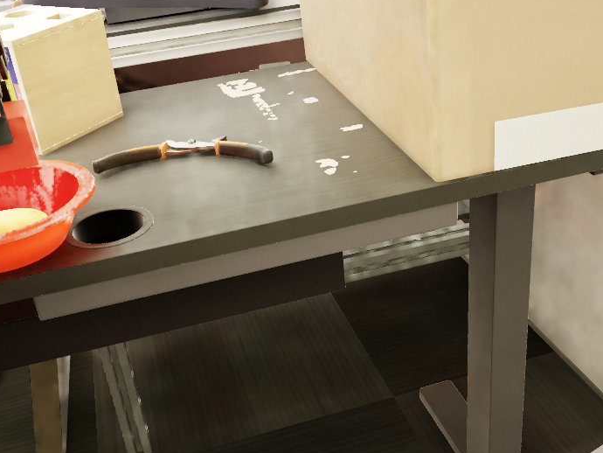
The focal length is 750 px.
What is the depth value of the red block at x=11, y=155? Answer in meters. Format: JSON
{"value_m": 0.626}
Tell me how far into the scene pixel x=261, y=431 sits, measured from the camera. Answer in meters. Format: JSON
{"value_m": 1.482}
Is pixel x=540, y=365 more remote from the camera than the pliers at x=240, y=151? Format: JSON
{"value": true}
